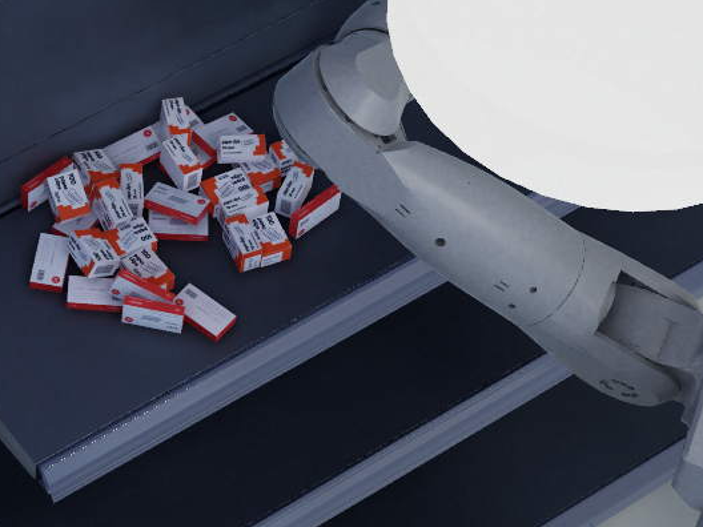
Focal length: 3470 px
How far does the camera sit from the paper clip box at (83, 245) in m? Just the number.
3.86

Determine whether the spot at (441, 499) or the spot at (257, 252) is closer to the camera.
spot at (257, 252)

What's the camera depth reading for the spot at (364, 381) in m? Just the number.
4.36

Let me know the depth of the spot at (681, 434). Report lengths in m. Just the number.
4.81

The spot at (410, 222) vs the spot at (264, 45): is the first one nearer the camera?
yes

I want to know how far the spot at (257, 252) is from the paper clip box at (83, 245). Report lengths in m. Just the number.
0.20

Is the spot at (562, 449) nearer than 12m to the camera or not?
yes

